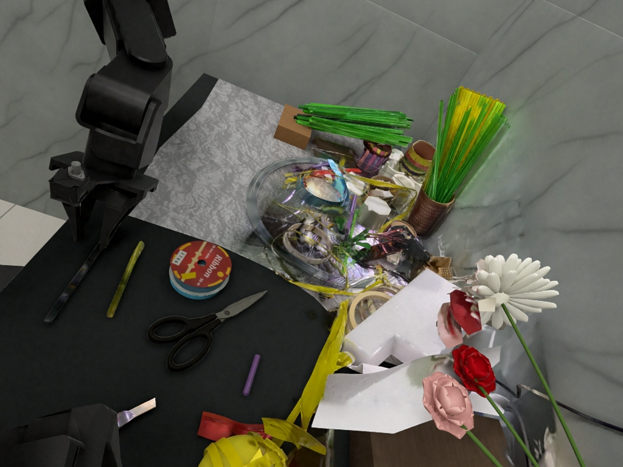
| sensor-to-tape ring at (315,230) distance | 0.67 m |
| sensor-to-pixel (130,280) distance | 0.48 m |
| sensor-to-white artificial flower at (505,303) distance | 0.37 m |
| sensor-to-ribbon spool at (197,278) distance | 0.47 m |
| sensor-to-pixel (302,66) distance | 0.93 m |
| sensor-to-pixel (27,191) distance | 1.27 m |
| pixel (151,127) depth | 0.42 m |
